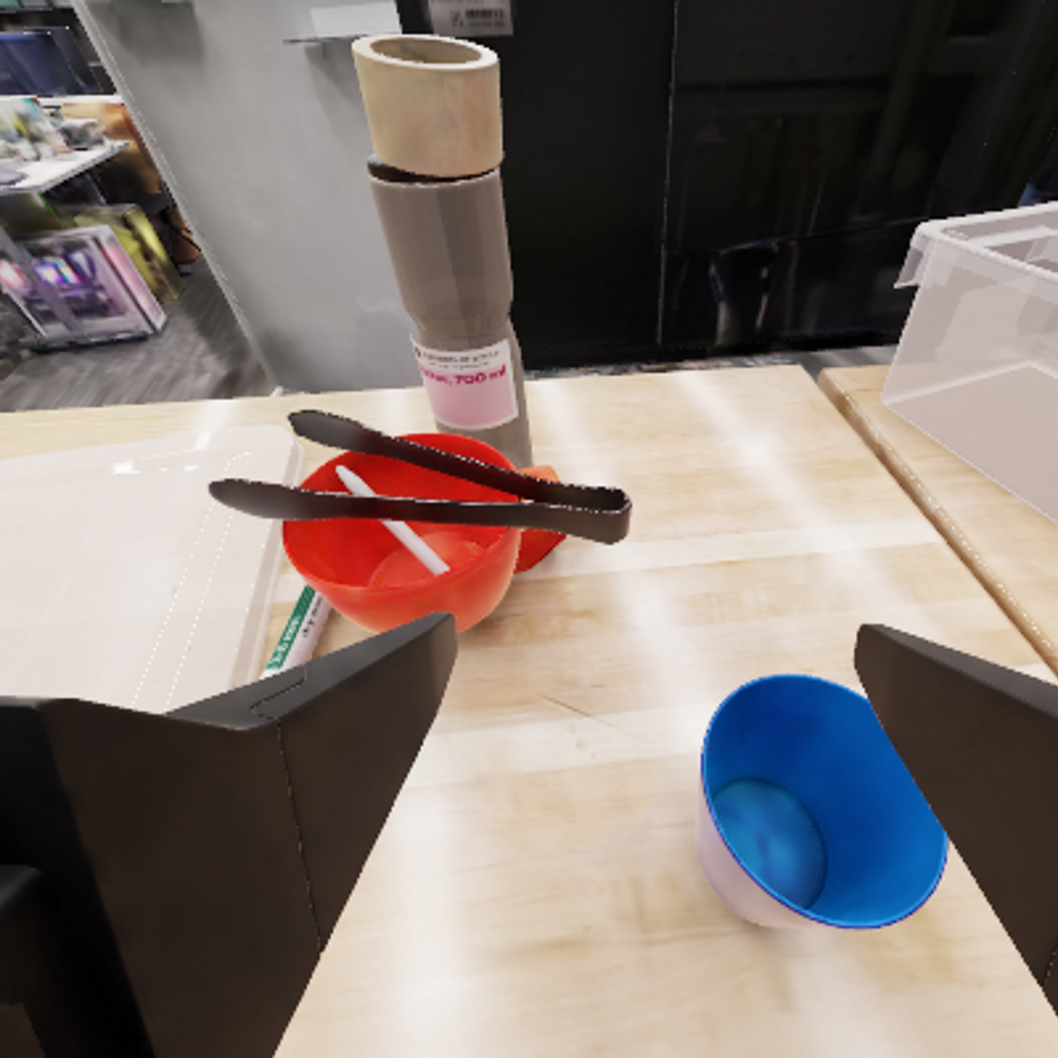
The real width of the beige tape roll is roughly 6.1 centimetres.
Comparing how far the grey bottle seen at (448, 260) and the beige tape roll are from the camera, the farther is the grey bottle.
